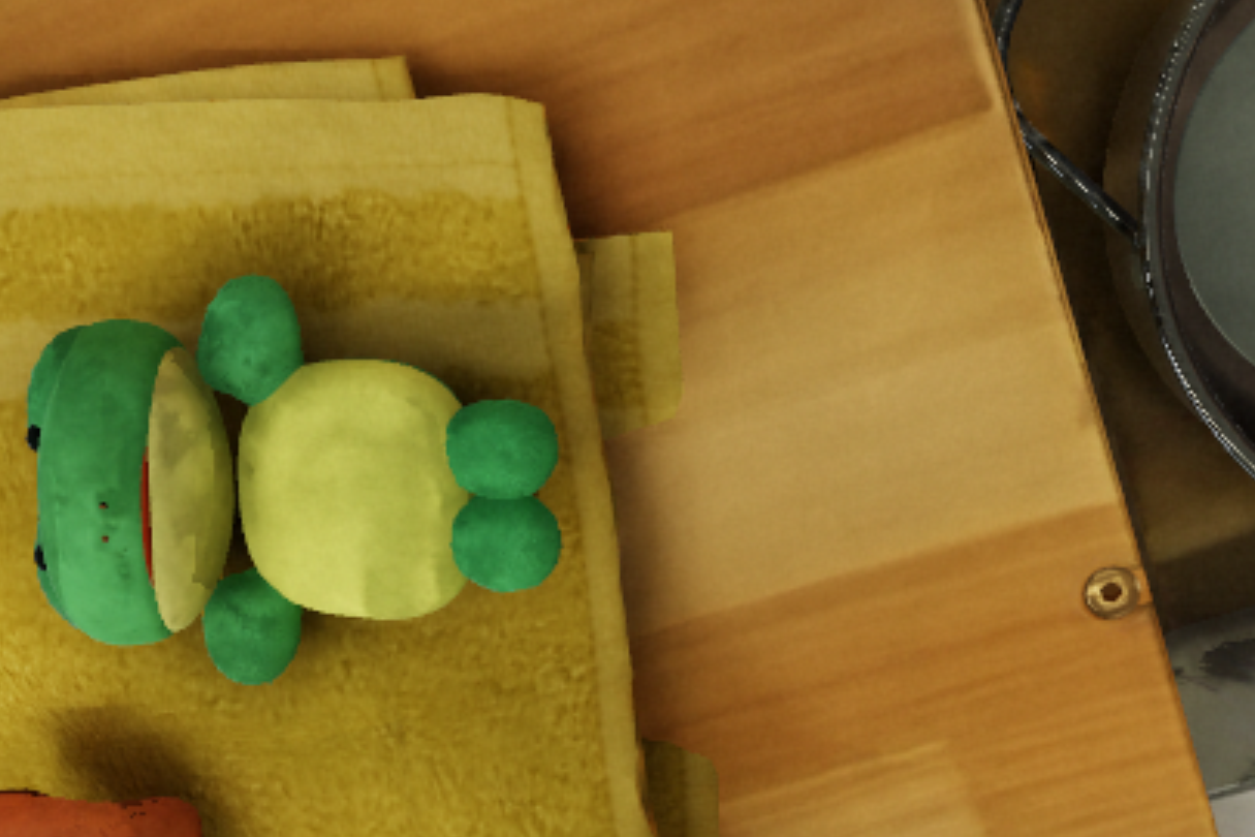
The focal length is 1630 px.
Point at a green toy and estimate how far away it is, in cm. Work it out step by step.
Location: (376, 531)
Endpoints: (34, 547), (520, 400)
Span in the image = sqrt((520 - 34)^2 + (547 - 400)^2) = 508 px
Real span: about 6.5 cm
Distance from the camera = focal length * real span / span in the image = 1630 * 6.5 / 508 = 20.9 cm
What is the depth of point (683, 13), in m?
0.229
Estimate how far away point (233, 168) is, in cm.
23.1
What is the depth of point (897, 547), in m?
0.251
